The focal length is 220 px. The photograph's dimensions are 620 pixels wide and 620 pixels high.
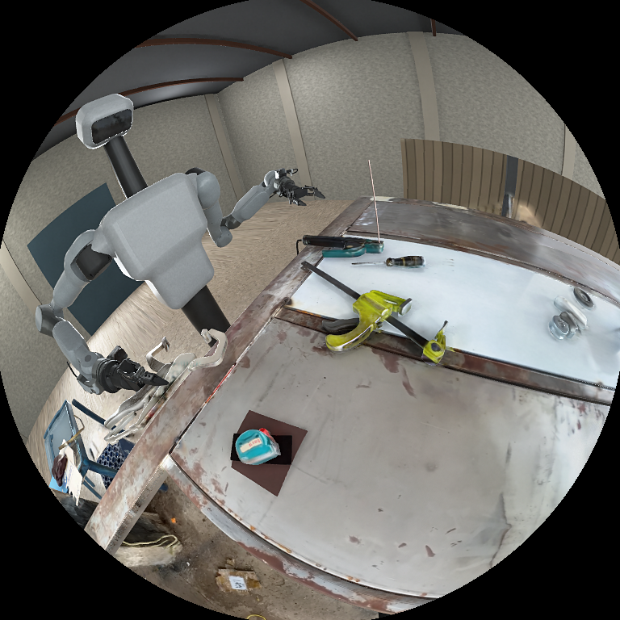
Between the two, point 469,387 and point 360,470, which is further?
point 469,387

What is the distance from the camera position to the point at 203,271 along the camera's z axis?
65.1 centimetres

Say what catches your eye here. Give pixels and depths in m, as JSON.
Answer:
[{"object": "electrode holder", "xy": [371, 246], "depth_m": 0.626}, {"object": "grey metal sheet panel", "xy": [437, 506], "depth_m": 0.185}, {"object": "teal tape measure", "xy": [262, 444], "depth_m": 0.282}, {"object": "rusty steel frame bar", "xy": [141, 479], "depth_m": 0.259}, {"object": "yellow green bar clamp", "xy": [374, 309], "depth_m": 0.447}]

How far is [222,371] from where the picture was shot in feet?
1.449

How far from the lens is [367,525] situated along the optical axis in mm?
192

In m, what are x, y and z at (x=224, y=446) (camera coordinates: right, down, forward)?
(-0.155, 0.247, 0.317)

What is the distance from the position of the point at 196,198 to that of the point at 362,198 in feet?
2.975

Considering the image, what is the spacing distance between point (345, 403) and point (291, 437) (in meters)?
0.110

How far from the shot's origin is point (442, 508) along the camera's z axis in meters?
0.179

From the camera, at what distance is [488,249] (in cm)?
57.2

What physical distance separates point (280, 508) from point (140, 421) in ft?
0.848

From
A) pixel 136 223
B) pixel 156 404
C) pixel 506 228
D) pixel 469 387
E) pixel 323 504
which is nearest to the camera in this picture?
pixel 323 504

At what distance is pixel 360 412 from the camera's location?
331 millimetres

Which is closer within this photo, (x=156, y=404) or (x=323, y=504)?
(x=323, y=504)

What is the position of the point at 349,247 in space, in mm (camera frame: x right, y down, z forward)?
(124, -194, 647)

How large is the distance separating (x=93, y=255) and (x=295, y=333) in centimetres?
55.9

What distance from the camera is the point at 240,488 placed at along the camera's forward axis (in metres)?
0.261

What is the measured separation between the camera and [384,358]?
39.6 cm
